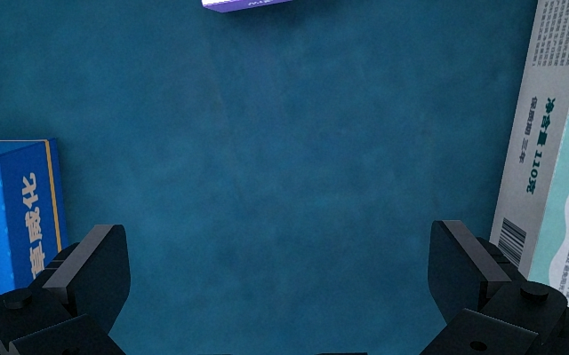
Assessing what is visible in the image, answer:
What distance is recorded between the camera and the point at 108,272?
0.133m

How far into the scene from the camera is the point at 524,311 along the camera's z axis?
3.85 inches

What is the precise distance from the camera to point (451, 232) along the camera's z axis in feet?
0.442

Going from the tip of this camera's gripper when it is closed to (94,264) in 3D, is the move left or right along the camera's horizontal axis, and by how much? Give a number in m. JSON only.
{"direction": "left", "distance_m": 0.043}

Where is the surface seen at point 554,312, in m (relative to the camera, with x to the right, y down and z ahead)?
(0.050, 0.025, 0.098)

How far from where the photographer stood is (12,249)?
19.9 cm

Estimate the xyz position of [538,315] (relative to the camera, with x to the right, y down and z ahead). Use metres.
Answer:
(0.046, 0.025, 0.097)

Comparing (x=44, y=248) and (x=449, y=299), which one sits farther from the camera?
(x=44, y=248)

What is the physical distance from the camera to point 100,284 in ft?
0.415

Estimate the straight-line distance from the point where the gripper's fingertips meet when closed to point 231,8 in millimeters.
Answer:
109

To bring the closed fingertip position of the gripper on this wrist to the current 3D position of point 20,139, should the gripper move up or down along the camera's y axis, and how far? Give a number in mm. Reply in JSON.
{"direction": "up", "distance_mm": 36}

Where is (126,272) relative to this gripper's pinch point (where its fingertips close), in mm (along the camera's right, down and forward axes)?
(-42, 7, -7)

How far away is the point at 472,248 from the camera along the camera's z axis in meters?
0.126

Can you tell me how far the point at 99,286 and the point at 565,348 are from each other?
0.101 metres

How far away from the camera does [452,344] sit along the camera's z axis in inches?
3.17

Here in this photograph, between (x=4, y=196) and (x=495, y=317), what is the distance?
173mm

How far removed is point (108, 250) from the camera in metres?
0.133

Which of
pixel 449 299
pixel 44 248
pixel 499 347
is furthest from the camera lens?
pixel 44 248

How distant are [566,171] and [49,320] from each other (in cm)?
18.3

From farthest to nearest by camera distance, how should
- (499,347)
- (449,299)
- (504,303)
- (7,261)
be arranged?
(7,261)
(449,299)
(504,303)
(499,347)

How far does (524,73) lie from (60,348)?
0.718ft

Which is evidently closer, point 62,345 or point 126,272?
point 62,345

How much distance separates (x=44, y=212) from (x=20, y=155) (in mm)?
30

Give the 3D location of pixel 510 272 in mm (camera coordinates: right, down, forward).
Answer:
(53, 22, 123)

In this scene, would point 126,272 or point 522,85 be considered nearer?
point 126,272

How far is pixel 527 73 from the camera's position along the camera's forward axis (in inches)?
9.05

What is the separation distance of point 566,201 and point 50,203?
0.212 metres
